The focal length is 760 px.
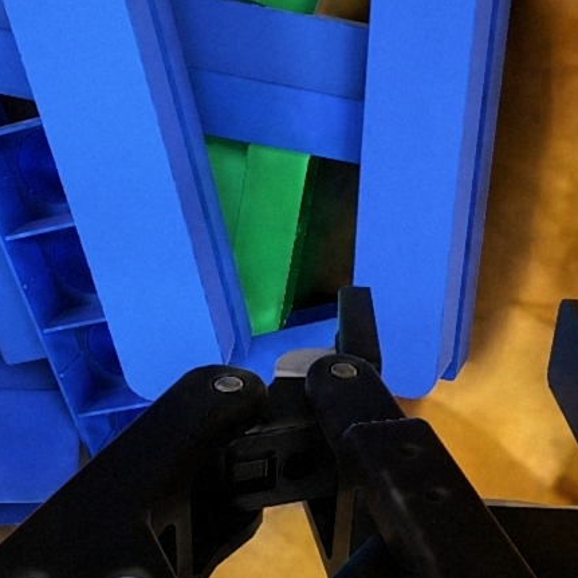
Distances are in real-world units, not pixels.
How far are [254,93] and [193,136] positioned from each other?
0.023 m

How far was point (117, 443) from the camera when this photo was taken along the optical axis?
10.5 cm

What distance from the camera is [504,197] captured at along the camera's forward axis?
24.9 cm

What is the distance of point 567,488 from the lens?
0.724 feet

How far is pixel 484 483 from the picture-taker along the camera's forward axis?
0.244m

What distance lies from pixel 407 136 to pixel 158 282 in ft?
0.256

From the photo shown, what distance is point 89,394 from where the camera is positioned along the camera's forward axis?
269 mm

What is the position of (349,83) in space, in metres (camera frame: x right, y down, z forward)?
(0.018, -0.060, 0.220)

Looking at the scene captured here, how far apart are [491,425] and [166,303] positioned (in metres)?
0.116

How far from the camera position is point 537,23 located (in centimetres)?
22.1

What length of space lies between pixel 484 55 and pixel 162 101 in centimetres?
8.9

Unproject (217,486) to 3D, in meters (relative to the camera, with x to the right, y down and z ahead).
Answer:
(-0.011, 0.031, 0.122)

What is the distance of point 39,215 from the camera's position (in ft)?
0.827

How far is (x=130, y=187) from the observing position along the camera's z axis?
0.196m

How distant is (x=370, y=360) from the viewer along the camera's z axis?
0.441 feet

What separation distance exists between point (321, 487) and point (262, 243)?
12.3cm

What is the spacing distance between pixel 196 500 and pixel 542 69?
169 millimetres

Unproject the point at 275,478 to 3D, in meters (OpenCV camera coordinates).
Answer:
(-0.002, 0.030, 0.123)
